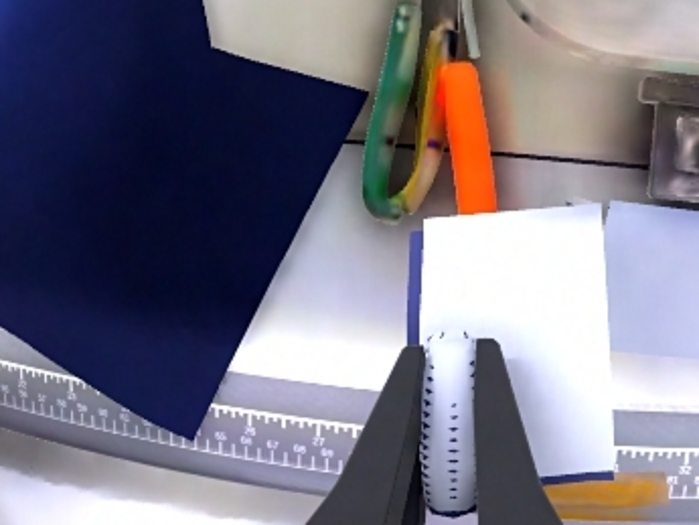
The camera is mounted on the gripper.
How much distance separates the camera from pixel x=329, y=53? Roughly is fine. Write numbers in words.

Twenty-three centimetres.

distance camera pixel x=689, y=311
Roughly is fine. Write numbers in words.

Twenty-one centimetres.

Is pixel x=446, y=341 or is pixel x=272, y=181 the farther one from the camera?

Pixel x=272, y=181.

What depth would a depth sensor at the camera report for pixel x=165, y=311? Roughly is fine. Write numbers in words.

Twenty-five centimetres.

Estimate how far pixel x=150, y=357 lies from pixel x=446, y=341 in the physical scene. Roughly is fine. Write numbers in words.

Seventeen centimetres.

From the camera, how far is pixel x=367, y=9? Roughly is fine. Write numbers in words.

Twenty-three centimetres.

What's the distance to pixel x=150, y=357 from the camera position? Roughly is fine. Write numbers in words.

Twenty-six centimetres.

